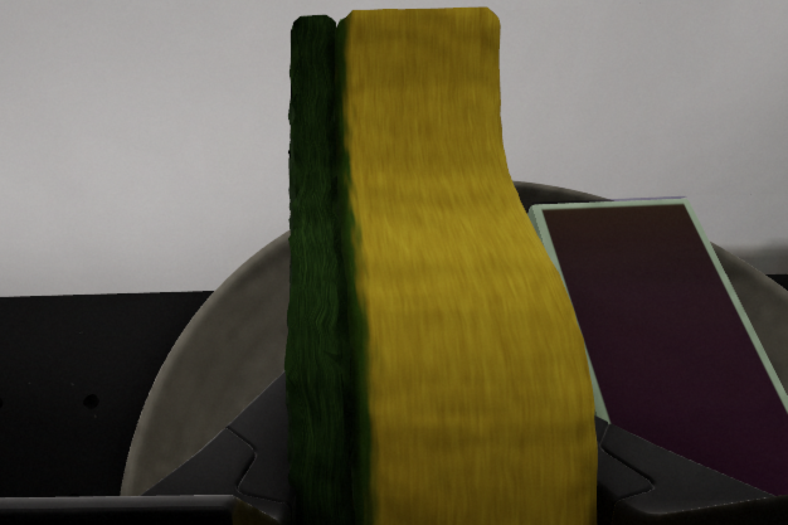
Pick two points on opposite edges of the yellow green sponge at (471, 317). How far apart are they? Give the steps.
True size ≈ 2.9 cm
Endpoints: (287, 322), (575, 315)
Apparent size = √((575 - 287)² + (322 - 315)²) = 288 px
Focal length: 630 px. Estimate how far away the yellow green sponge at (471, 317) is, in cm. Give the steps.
Distance from the camera = focal length · true size / apparent size = 630 · 2.9 / 288 = 6.3 cm
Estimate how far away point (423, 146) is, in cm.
8.5
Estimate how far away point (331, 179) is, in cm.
8.3
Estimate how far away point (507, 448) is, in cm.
5.8
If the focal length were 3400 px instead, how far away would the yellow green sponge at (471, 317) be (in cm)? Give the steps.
Distance from the camera = focal length · true size / apparent size = 3400 · 2.9 / 288 = 34.2 cm
